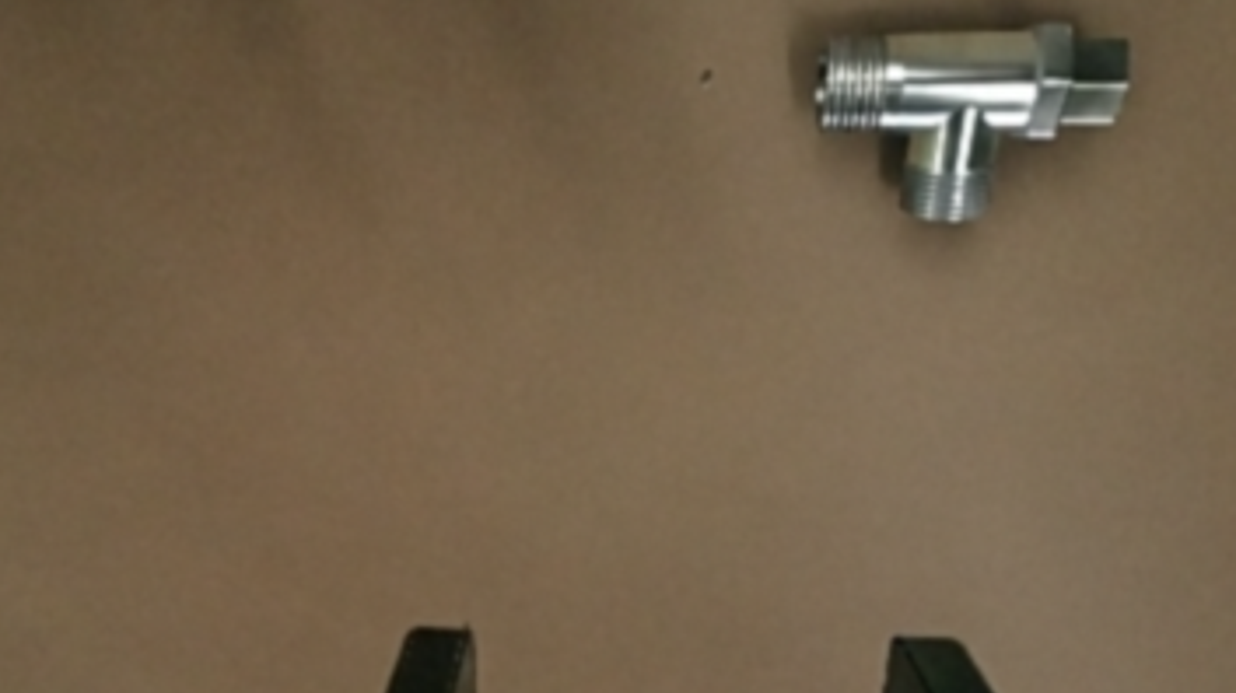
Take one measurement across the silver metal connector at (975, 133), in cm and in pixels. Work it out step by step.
Physical span ≈ 3.6 cm
Edges: (970, 32), (980, 214)
Apparent span = sqrt((980 - 970)^2 + (214 - 32)^2) = 182 px
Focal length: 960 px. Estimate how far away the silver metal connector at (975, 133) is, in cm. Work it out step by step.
Depth = focal length * physical span / apparent span = 960 * 3.6 / 182 = 19.0 cm
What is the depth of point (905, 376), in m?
0.239
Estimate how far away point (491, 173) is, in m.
0.222
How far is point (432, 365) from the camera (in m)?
0.245
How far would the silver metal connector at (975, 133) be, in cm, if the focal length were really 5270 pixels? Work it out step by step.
Depth = focal length * physical span / apparent span = 5270 * 3.6 / 182 = 104.2 cm
